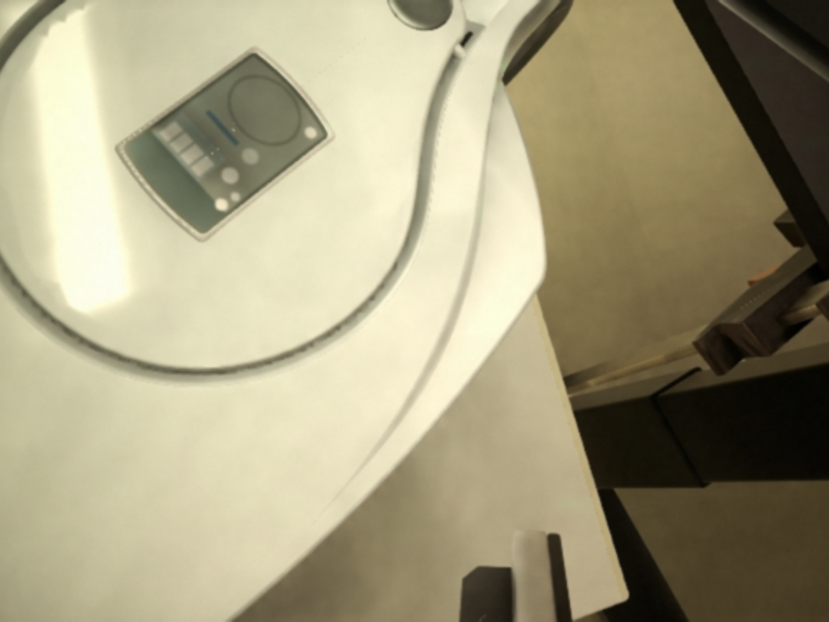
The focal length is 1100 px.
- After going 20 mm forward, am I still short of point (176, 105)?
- Yes
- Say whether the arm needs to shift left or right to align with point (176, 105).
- Left
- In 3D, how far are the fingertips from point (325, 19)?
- 134 mm
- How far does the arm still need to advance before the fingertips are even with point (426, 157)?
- 73 mm
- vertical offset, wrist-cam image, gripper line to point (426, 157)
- 61 mm up
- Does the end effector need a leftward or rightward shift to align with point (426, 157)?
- Left
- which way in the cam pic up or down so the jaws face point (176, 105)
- Up
